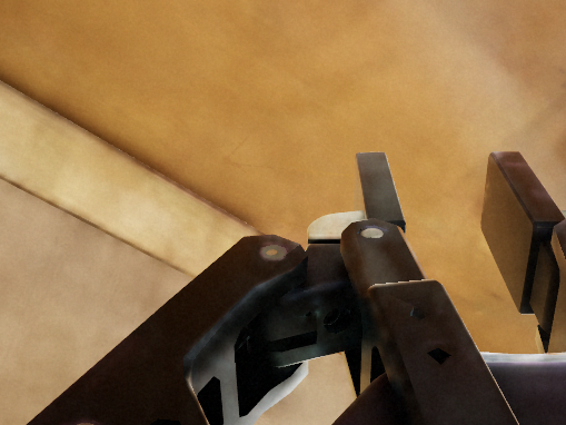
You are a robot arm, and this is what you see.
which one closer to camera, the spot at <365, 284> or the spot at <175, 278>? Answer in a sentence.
Pretty sure it's the spot at <365, 284>.
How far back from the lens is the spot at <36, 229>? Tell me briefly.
Roughly 26.4 cm.
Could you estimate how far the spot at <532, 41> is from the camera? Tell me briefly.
Roughly 27.4 cm from the viewpoint.
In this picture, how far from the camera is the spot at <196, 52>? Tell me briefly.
Around 28.0 cm.
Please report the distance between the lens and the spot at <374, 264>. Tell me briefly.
Around 11.6 cm.
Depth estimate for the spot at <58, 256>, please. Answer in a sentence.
The depth is 26.5 cm.
